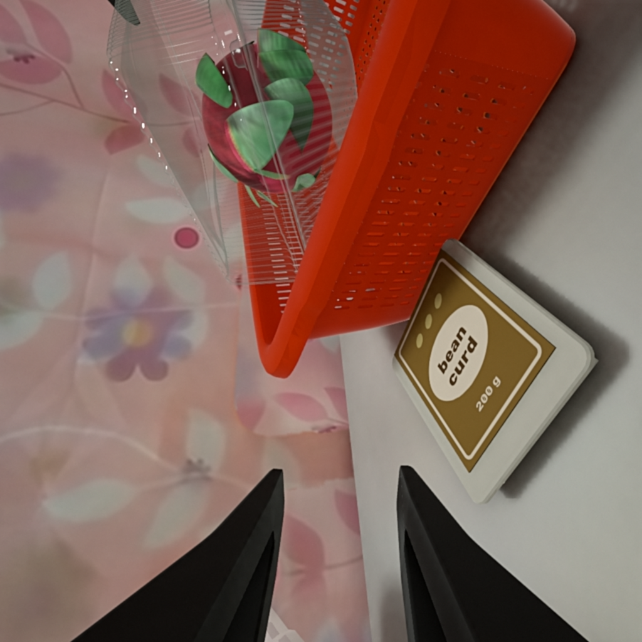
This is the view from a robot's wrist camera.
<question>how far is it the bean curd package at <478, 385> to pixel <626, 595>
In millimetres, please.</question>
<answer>Roughly 96 mm</answer>
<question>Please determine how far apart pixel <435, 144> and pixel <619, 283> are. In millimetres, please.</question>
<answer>Roughly 100 mm</answer>
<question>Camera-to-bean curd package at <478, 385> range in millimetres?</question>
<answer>Roughly 207 mm</answer>
